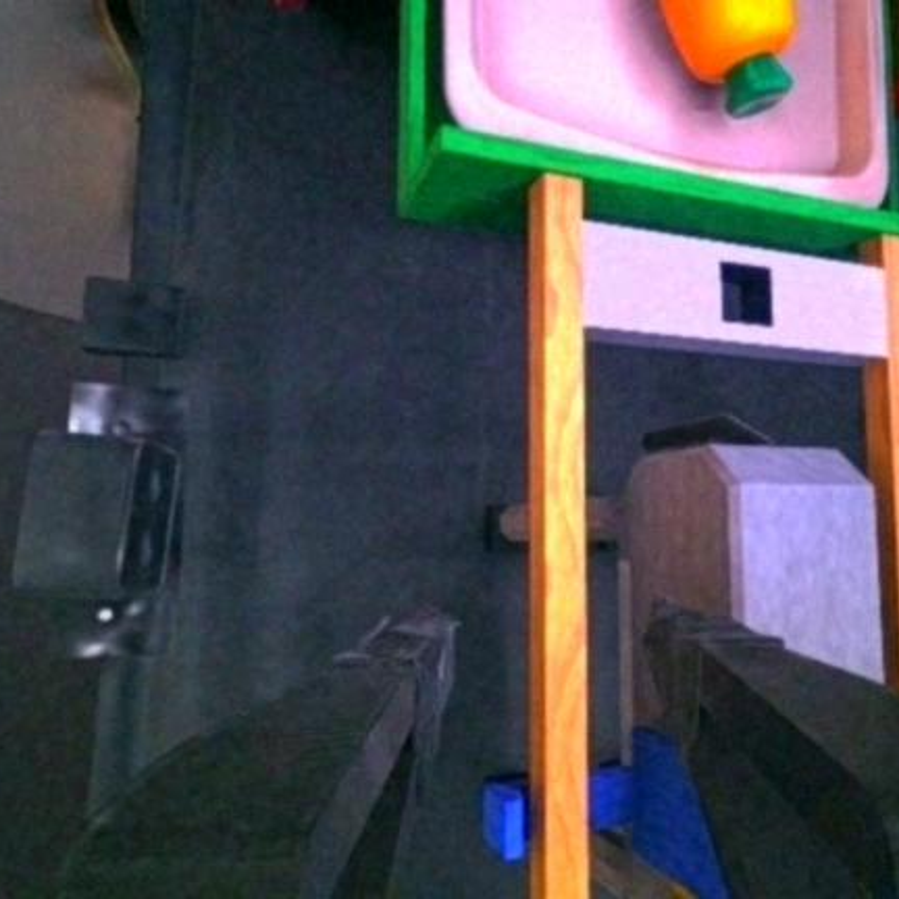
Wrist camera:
Say how the jaws should travel, in their own frame, to arrive at the cart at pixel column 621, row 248. Round it. Answer: right by 2 cm; up by 5 cm; forward by 8 cm
Is the arm lined up on pixel column 727, row 450, give or take 2 cm? Write 1 for yes and 0 for no. Answer: 0
Measure the gap from the fingertips to pixel column 891, row 365. Round it. Answer: 14 cm
Pixel column 554, row 36: how far in front of the fingers, along the direction the hand points? Round it. Answer: 15 cm
How far ahead of the fingertips is pixel column 727, row 450, measured along the gripper's pointing direction? Round it. Answer: 5 cm
Could you work out how far sideways the hand needs to shift to line up with pixel column 554, row 36? Round it. Answer: right by 1 cm
Teleop question: on the wrist feed, do I drive up or down to aim at pixel column 554, row 36? Answer: up
